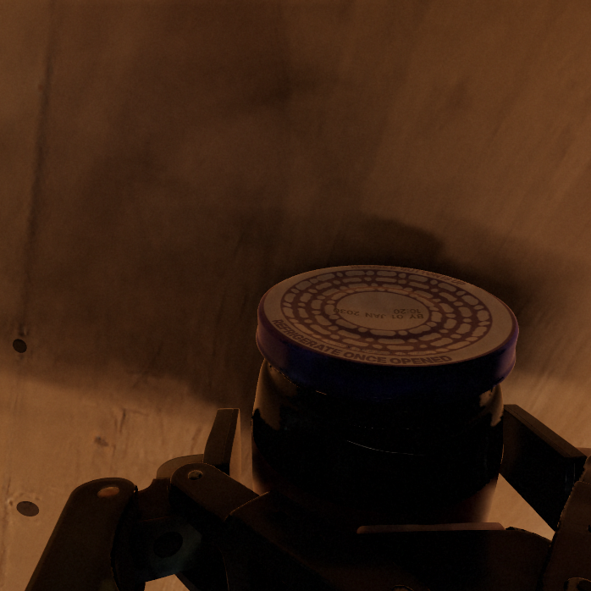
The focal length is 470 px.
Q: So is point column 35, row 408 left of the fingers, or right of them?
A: Left.
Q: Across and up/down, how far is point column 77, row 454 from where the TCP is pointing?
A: Left: 107 millimetres and down: 20 millimetres.
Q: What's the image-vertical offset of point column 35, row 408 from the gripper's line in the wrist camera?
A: Up: 1 millimetre.
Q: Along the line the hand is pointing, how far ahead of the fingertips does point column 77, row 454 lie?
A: 16 millimetres.
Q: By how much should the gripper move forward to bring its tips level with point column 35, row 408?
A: 11 millimetres.
